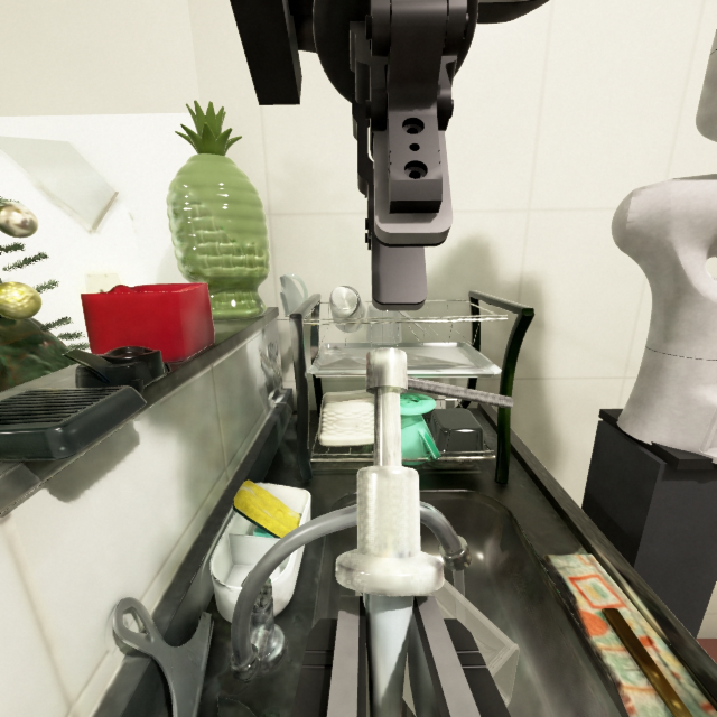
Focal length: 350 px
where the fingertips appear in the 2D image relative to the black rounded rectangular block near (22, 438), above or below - Below.
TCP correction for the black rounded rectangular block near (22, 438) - 22.4 centimeters left; 3.0 centimeters up.
